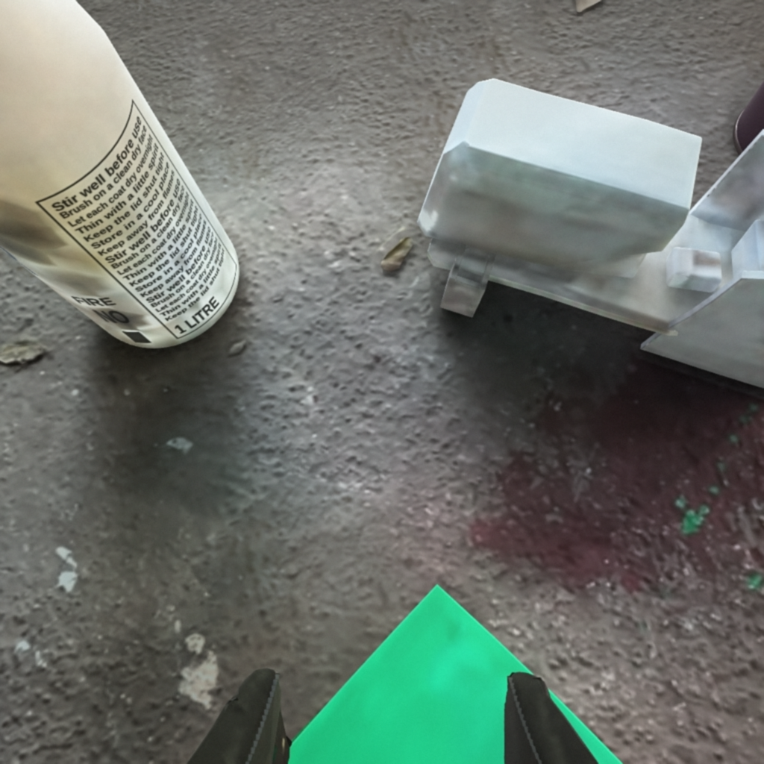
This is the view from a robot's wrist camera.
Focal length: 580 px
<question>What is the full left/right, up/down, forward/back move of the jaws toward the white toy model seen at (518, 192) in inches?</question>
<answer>right 2.4 inches, then up 2.1 inches, then forward 9.2 inches</answer>
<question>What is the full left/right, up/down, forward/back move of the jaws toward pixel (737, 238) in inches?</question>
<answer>right 7.9 inches, then up 0.9 inches, then forward 11.0 inches</answer>
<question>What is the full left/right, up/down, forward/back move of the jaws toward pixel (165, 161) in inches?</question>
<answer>left 4.4 inches, then up 2.7 inches, then forward 9.4 inches</answer>
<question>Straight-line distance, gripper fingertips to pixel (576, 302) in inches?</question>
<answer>10.8 inches</answer>
